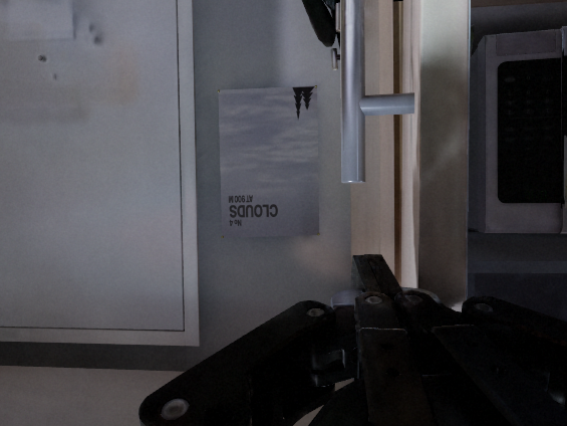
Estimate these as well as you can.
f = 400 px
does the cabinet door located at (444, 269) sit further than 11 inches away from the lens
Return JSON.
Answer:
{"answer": false}
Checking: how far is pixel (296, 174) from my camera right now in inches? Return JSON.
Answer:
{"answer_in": 49}
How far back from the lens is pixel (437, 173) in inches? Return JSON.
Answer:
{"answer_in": 6}
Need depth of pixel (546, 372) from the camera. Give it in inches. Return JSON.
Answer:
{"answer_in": 4}
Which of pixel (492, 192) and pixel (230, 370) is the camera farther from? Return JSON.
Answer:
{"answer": "pixel (492, 192)"}
